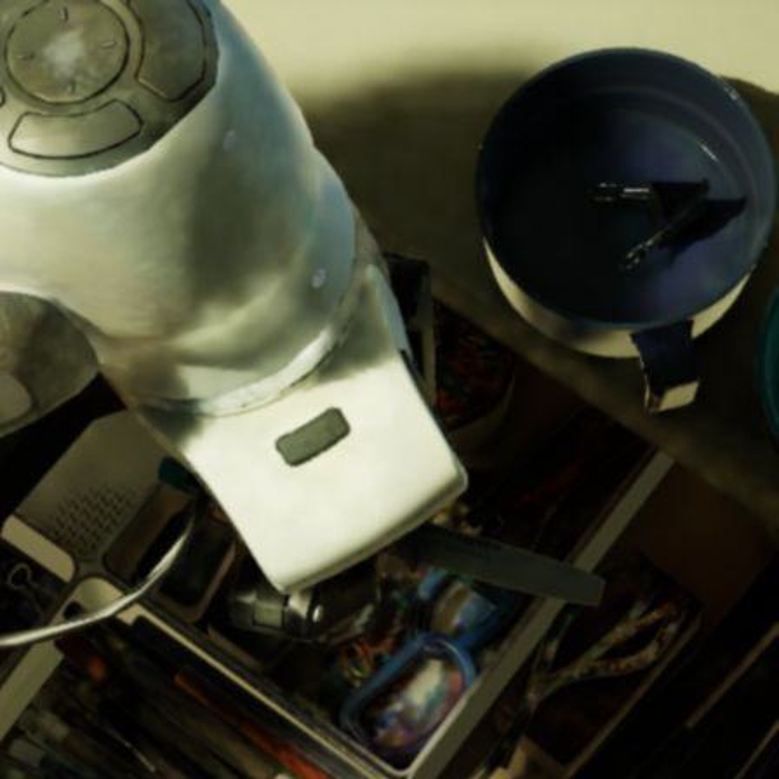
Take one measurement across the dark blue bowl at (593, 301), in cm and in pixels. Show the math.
Physical size ≈ 11.2 cm
Opposite edges: (554, 340), (686, 60)
Size in pixels = sqrt((686 - 554)^2 + (340 - 60)^2) = 310 px
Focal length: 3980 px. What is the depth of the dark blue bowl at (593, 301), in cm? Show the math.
Distance from the camera = focal length * physical size / size in pixels = 3980 * 11.2 / 310 = 143.8 cm
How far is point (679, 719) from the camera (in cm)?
157.0
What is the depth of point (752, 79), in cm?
148.4
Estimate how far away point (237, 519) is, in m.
1.113
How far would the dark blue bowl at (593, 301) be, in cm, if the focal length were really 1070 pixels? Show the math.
Distance from the camera = focal length * physical size / size in pixels = 1070 * 11.2 / 310 = 38.7 cm
